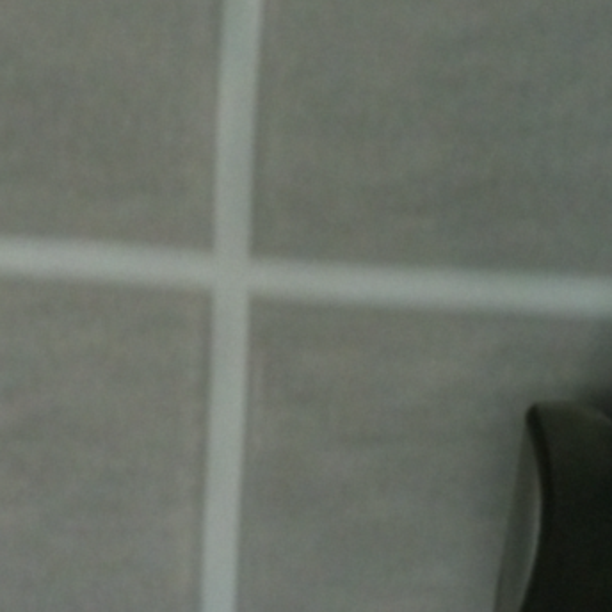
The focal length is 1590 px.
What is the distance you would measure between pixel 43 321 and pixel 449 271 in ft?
0.105

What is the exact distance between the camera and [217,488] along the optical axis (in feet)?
0.422

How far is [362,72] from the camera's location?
0.117 m

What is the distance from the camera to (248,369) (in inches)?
4.93

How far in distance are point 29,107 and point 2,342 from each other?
0.063 feet

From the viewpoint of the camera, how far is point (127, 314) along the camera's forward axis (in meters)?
0.125

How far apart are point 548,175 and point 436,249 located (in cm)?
1.0

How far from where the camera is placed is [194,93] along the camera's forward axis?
0.390ft

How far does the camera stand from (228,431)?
12.7 centimetres

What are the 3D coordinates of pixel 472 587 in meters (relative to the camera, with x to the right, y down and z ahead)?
(0.014, 0.023, 0.131)

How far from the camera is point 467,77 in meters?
0.118

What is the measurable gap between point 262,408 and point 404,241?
0.058 feet

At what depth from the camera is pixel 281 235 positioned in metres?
0.122

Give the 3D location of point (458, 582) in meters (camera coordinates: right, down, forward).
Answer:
(0.013, 0.023, 0.131)

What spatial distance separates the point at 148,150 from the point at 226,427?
23mm

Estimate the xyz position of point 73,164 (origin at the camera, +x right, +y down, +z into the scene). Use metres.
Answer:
(-0.018, -0.011, 0.121)

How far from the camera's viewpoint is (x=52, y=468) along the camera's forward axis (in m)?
0.129

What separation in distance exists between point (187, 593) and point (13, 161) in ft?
0.127
